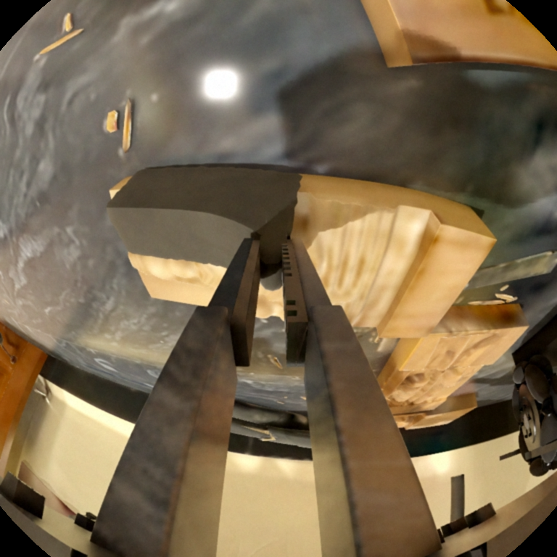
Let me know the depth of the dark grey rolled sheets at 267,435. Answer: 44.0 cm.
At what distance from the camera does the flat grey strip at 491,272 appear? Answer: 15.1 cm.
What's the range from the camera to the spot at pixel 294,181? Answer: 11.4 cm.
In this picture, how far from the camera is the spot at pixel 398,250? Answer: 12.3 cm.
So how far away from us is the wood chip at 125,143 in this picture? Answer: 11.9 cm.
What is the depth value of the spot at pixel 479,228? Answer: 10.1 cm.
What depth does the camera see the spot at pixel 492,354 at? Answer: 19.2 cm.
the camera and the spot at pixel 484,319 more than 9 cm apart? Reply YES or NO. Answer: YES.
